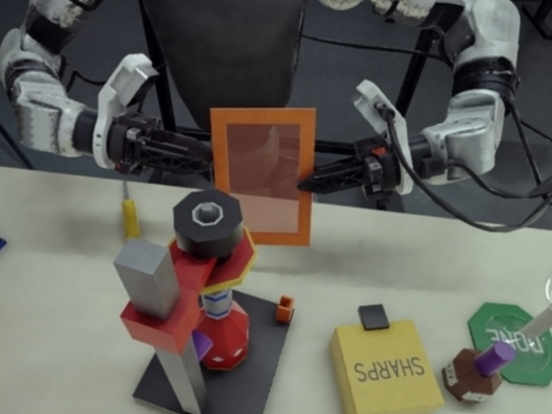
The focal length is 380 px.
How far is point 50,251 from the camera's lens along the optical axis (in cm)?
48.3

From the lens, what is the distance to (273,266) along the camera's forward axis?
48.9 centimetres

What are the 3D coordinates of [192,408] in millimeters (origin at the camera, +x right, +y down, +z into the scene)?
(-77, 186, 340)

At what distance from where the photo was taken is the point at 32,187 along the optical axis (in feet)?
1.825

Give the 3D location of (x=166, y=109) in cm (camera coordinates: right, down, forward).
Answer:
(-43.8, -38.7, 150.3)

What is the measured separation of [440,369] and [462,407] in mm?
40

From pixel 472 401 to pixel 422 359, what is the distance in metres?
0.077

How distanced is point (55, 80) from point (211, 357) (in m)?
0.377

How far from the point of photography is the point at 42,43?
1.667ft

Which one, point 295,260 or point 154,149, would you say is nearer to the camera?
point 154,149

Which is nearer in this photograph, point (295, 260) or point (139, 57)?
point (139, 57)

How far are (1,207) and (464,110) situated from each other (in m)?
0.616

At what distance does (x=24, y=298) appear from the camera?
437 millimetres

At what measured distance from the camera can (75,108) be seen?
38.7cm

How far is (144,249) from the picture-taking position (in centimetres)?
17.4

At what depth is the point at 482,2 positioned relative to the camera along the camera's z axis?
0.448 meters

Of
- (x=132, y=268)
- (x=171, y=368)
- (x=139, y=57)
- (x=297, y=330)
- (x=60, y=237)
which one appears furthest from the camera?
(x=60, y=237)
